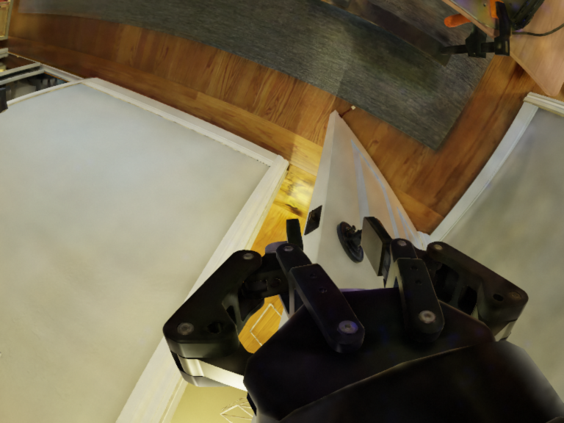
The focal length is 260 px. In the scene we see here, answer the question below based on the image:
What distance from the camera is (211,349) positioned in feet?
0.23

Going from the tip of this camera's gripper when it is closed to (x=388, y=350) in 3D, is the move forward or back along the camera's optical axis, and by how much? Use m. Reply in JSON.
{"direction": "back", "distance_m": 0.104}

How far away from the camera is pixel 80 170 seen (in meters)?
0.67

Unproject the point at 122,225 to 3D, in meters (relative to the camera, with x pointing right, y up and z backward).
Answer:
(-0.421, -0.036, -0.603)

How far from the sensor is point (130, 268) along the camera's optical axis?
1.727 ft

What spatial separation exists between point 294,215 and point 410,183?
65.1 cm

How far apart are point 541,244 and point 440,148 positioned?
66.5 cm

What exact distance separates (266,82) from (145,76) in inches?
28.03

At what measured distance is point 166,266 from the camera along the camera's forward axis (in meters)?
0.58

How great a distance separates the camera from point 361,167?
2.621 feet

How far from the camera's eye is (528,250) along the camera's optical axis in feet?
2.09

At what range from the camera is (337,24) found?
35.52 inches

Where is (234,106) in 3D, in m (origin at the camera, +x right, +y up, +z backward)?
(-0.232, 0.515, -1.199)

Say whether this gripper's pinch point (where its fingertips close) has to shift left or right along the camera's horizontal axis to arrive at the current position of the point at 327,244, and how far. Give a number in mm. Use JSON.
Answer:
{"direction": "right", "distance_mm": 23}

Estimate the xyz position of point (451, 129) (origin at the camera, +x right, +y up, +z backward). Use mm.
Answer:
(801, 388, -1021)

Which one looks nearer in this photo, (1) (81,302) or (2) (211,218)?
(1) (81,302)

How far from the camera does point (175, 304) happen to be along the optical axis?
1.690ft

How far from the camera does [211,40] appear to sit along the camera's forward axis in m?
1.03

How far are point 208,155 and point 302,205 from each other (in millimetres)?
596

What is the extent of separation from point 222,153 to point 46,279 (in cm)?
84.6

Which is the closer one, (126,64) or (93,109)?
(93,109)

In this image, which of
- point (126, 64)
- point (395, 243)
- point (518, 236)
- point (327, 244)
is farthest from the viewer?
point (126, 64)

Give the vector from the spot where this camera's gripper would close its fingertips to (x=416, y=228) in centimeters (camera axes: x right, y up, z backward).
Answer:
(72.1, -7.9, -116.4)

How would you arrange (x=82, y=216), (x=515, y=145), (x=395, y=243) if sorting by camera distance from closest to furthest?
(x=395, y=243)
(x=82, y=216)
(x=515, y=145)

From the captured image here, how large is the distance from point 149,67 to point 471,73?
5.295 feet

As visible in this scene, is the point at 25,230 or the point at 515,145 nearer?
the point at 25,230

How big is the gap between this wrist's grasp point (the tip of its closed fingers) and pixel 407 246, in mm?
59
